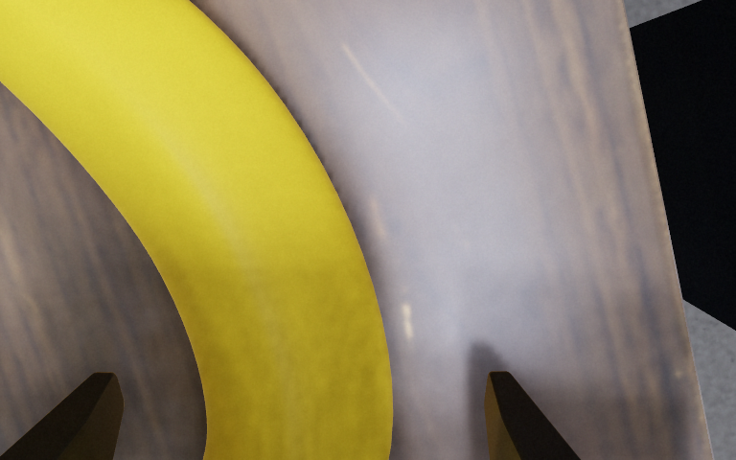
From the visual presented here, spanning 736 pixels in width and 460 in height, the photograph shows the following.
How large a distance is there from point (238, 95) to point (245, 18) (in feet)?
0.114

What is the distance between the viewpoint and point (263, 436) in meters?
0.121

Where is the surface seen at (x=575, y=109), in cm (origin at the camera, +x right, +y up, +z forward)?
(4.4, 2.6, 14.6)

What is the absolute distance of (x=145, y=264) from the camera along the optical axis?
0.505 ft

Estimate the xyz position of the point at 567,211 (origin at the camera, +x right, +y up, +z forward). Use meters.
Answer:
(0.044, 0.004, 0.150)

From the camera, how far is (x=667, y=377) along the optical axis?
15.5cm

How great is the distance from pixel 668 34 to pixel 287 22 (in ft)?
0.676

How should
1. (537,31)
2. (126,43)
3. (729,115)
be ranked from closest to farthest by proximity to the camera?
1. (126,43)
2. (537,31)
3. (729,115)

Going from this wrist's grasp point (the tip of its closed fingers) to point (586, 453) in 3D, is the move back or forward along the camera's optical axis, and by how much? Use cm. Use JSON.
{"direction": "forward", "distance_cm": 1.9}

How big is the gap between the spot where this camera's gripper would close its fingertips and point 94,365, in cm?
5.3

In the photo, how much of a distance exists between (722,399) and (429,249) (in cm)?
109.1

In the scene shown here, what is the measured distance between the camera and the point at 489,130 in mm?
148

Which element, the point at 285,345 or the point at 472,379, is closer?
the point at 285,345

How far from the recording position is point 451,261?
0.152 meters

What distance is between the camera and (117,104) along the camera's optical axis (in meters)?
0.112

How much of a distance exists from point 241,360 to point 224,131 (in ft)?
0.131

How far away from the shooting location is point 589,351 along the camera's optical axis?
155 millimetres

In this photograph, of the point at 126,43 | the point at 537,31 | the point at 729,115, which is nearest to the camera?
the point at 126,43

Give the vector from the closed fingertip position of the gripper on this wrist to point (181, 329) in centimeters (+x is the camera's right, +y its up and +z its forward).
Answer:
(-2.9, 1.0, 1.6)

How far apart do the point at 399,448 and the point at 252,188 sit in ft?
0.253

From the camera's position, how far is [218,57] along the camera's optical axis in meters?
0.119

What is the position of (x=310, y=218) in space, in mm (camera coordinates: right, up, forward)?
(-10, 2, 121)

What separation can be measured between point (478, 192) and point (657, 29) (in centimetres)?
19.5

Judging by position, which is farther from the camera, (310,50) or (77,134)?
(310,50)

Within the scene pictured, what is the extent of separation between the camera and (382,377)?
12.9 cm

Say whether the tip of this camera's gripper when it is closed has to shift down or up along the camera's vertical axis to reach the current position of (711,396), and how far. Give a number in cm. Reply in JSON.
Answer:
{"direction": "down", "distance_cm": 22.6}

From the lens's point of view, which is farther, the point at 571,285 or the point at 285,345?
the point at 571,285
